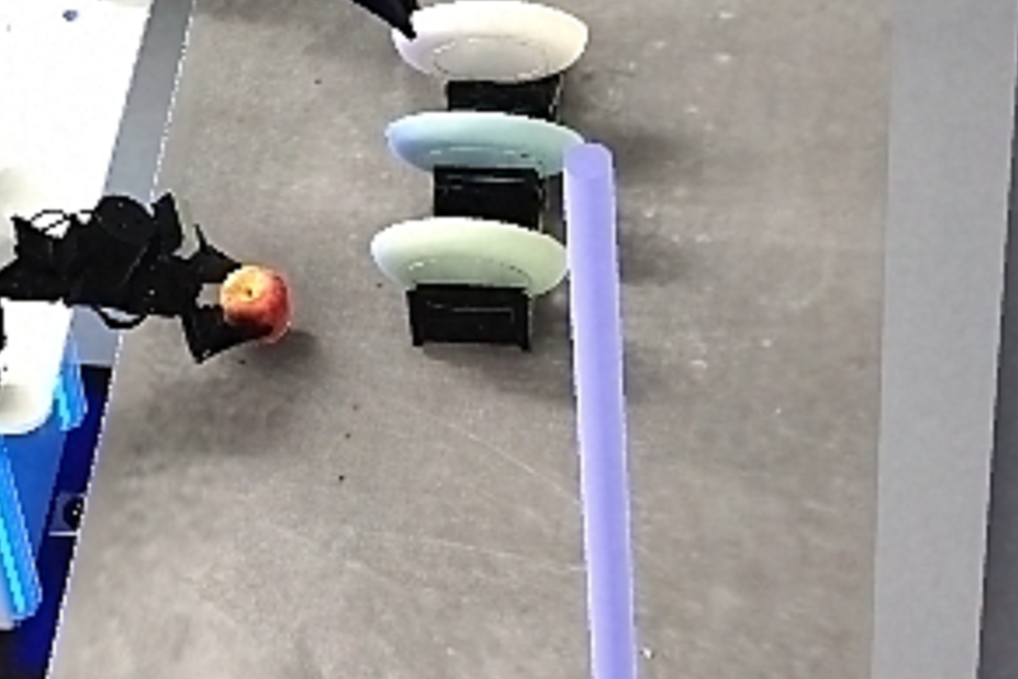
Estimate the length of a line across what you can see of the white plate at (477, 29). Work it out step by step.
True size ≈ 19.3 cm
Edges: (395, 42), (587, 42)
Apparent size = 587 − 395 = 192 px
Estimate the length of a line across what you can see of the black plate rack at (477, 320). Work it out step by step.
True size ≈ 12.3 cm
Edges: (409, 313), (534, 317)
Apparent size = √((534 − 409)² + (317 − 313)²) = 125 px
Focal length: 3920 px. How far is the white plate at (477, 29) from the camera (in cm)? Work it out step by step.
Distance = focal length × true size / apparent size = 3920 × 19.3 / 192 = 394.0 cm
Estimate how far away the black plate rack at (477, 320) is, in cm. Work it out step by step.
Distance = focal length × true size / apparent size = 3920 × 12.3 / 125 = 385.7 cm
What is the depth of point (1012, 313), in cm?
202.1
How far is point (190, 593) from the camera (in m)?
3.703
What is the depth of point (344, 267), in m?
3.955
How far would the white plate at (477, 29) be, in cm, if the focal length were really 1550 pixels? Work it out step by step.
Distance = focal length × true size / apparent size = 1550 × 19.3 / 192 = 155.8 cm
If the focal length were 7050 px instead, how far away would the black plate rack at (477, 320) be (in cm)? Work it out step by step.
Distance = focal length × true size / apparent size = 7050 × 12.3 / 125 = 693.7 cm
